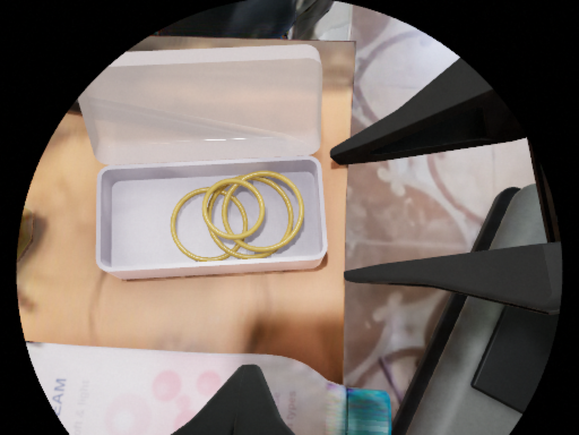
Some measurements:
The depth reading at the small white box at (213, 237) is 22.3 centimetres.
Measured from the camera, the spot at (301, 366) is 21.5 centimetres away.
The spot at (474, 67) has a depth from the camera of 1.7 centimetres.
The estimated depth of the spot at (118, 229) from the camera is 23.0 centimetres.
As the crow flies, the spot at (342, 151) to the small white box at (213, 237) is 6.0 centimetres.
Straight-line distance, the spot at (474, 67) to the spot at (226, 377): 20.8 centimetres.
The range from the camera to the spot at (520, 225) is 87.2 centimetres.
